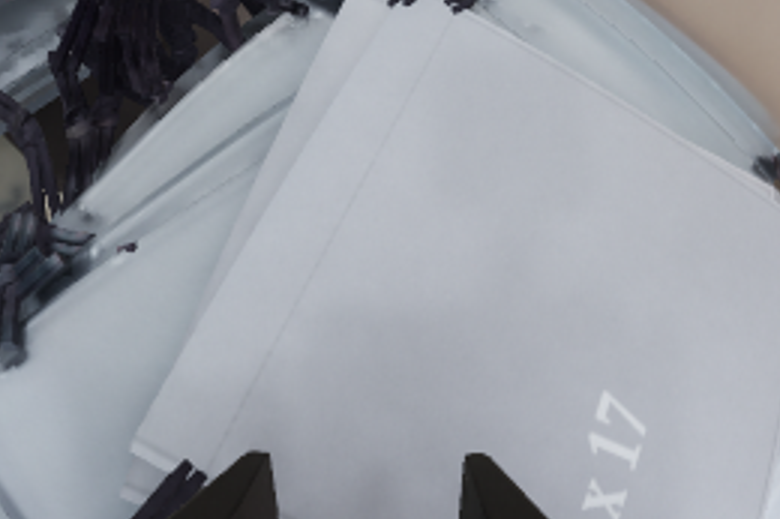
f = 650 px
1. Which way to the spot at (13,265) from the tool tip, left or right?
left
2. how far to the spot at (382,196) from gripper tips in each direction
Measure in cm.
right: 0.1 / up: 1.0 / forward: 9.3
3. For the spot at (394,496), what's the left/right correction for the gripper? Measure in cm.
right: 0.4
